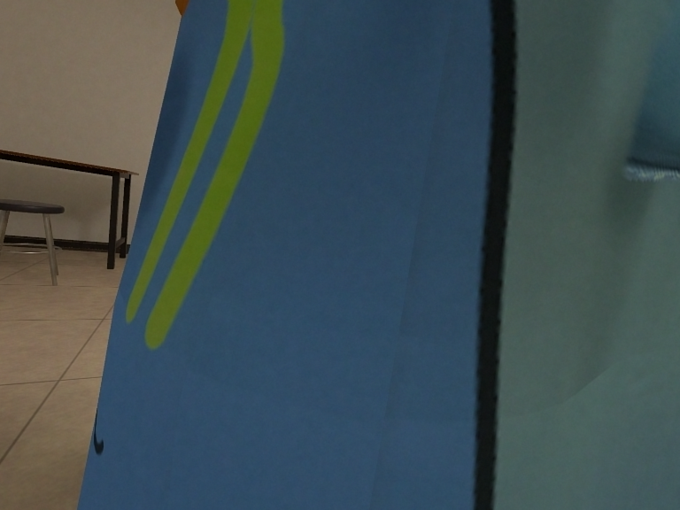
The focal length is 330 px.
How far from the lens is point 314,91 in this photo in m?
0.087

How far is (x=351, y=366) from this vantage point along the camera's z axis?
0.243 ft

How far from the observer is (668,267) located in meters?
0.130

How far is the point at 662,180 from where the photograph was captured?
106mm

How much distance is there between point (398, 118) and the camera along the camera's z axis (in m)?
0.077

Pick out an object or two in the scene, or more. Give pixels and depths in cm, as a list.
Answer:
- blue curtain (336, 300): 7.7 cm

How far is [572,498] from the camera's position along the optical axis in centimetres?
10.4

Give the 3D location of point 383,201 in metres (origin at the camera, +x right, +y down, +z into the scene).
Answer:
(0.011, -0.012, 0.076)

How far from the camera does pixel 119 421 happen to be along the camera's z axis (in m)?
0.119

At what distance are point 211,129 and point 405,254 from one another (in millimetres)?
78

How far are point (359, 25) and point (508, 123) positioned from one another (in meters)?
0.047

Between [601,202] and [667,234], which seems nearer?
[601,202]

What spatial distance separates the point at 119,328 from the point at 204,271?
0.055 metres

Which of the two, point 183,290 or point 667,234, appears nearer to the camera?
point 183,290

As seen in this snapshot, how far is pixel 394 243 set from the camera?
0.074 metres

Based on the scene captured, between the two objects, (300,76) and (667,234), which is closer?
(300,76)

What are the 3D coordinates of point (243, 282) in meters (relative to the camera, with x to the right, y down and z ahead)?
(-0.023, 0.007, 0.086)

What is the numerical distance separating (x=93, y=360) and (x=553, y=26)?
5.530 feet
